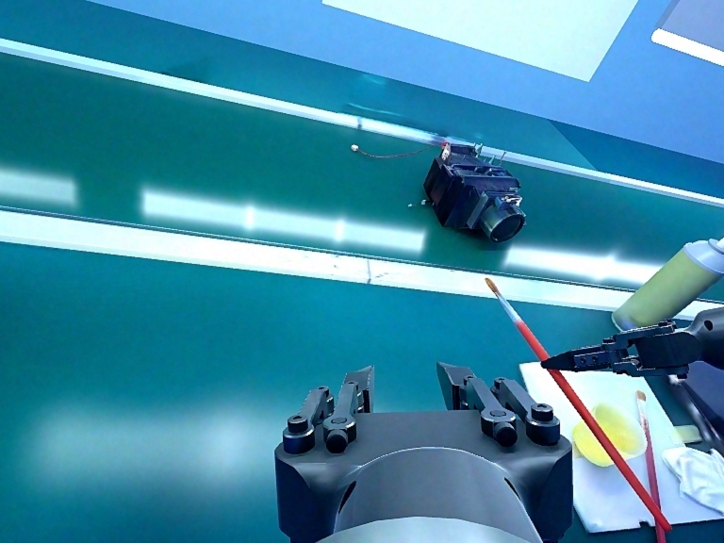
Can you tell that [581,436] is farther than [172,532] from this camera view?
Yes

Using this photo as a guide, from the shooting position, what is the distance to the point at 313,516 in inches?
4.18

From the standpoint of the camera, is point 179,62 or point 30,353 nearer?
point 30,353

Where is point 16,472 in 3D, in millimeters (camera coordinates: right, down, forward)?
(-273, 159, 314)

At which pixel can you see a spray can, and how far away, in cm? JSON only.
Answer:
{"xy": [689, 267], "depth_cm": 51.6}

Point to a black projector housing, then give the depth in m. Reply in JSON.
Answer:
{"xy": [463, 199], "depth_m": 0.666}

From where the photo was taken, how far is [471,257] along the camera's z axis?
0.665 m

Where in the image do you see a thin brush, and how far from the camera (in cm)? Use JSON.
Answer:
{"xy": [650, 476], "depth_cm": 42.5}

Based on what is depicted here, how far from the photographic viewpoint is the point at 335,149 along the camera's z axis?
829 mm

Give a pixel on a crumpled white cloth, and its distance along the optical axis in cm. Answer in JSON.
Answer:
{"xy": [713, 485], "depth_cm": 42.5}

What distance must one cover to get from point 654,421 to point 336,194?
59.8 centimetres

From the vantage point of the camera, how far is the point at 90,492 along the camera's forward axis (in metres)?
0.315

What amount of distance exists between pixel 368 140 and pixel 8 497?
818 millimetres

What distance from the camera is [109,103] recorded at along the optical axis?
0.742m

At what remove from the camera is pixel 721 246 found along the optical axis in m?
0.500

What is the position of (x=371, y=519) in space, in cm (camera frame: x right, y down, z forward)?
(0.2, 4.9, 7.4)

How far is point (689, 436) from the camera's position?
1.593 ft

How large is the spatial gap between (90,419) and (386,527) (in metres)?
0.404

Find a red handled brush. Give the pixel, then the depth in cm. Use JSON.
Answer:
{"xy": [653, 510], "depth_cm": 31.1}

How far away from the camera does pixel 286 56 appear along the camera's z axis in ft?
3.872

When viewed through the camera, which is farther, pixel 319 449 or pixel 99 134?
pixel 99 134

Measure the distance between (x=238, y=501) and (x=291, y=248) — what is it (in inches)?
13.24
